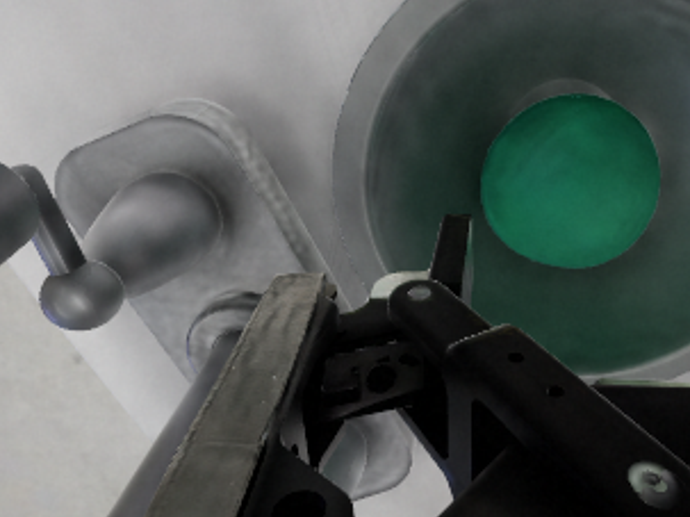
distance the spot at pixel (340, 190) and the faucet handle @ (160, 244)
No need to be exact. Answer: Roughly 2 inches.
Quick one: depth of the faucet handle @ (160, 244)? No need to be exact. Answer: Roughly 7 inches.
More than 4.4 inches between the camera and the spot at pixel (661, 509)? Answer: No.
